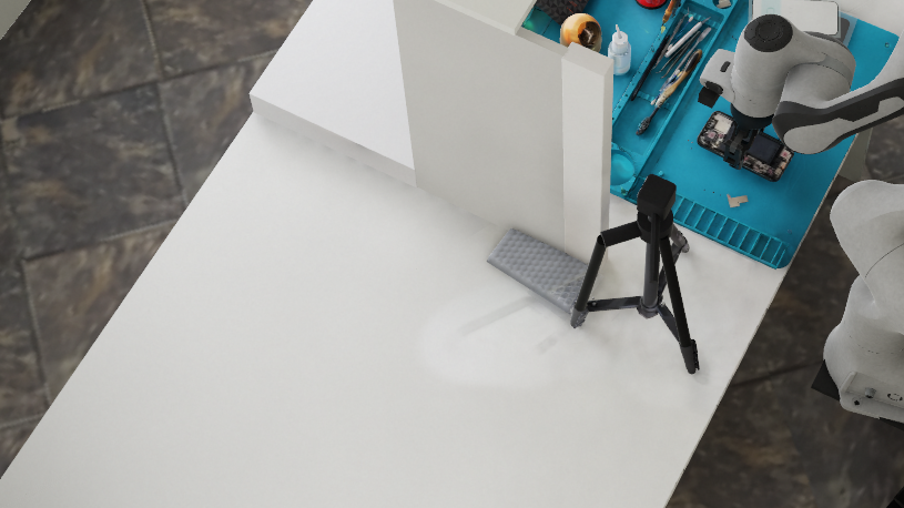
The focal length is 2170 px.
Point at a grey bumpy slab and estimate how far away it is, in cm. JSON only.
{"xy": [554, 290], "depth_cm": 335.8}
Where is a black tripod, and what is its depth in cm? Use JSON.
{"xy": [660, 214], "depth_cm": 299.7}
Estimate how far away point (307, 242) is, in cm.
342.2
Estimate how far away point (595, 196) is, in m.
3.182
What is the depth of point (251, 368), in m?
3.309
